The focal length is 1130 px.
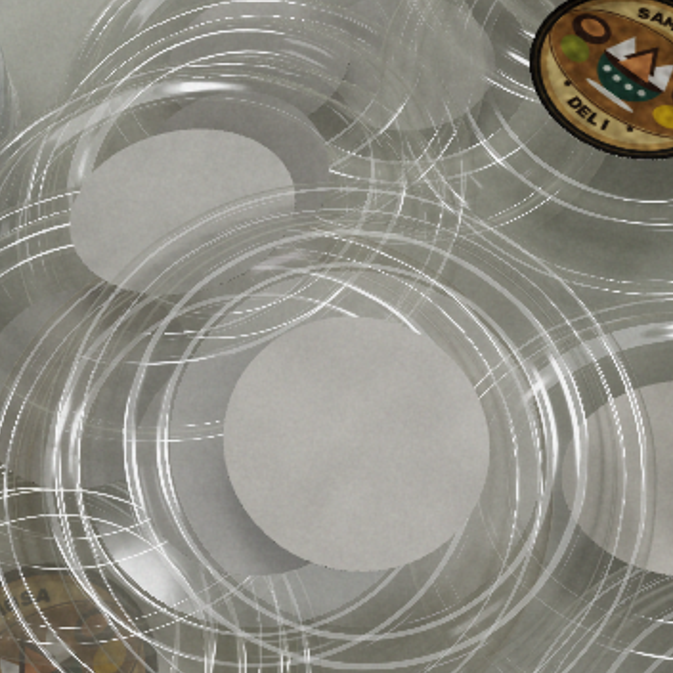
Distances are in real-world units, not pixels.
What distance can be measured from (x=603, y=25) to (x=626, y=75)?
19 millimetres

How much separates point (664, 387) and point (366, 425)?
0.100m

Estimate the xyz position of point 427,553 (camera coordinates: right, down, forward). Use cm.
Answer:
(2.1, 5.1, 26.4)

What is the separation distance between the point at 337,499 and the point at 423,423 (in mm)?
29

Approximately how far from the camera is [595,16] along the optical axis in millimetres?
369

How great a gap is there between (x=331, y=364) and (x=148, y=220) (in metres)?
0.075

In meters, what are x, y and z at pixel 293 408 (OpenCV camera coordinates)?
(-0.010, 0.017, 0.275)

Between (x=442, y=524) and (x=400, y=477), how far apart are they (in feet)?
0.049

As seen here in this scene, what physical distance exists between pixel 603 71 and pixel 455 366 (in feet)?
0.419

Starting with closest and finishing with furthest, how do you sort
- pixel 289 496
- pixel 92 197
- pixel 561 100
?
pixel 289 496 < pixel 92 197 < pixel 561 100

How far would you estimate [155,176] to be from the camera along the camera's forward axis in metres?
0.329

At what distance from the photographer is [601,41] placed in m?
0.365

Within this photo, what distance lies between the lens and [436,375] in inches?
11.09

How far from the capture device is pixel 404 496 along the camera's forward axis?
269 millimetres

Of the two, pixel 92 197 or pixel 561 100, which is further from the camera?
pixel 561 100

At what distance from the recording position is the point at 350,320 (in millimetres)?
285

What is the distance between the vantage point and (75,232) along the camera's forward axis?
317 mm

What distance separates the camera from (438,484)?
0.271 metres

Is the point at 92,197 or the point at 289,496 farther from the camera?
the point at 92,197

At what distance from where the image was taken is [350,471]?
0.886ft

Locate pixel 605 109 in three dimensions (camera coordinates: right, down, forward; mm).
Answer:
(81, -68, 354)

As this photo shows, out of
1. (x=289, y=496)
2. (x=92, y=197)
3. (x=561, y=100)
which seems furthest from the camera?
(x=561, y=100)

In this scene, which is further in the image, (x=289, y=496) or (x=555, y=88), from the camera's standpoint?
(x=555, y=88)
